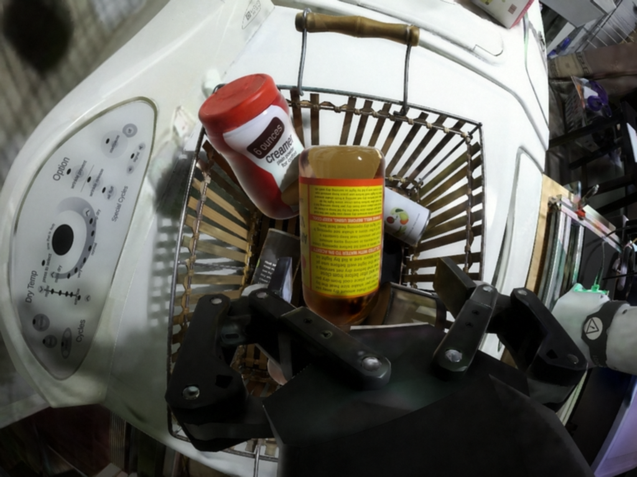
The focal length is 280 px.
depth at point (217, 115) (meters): 0.18
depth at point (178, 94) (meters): 0.28
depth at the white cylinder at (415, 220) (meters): 0.26
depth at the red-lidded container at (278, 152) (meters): 0.21
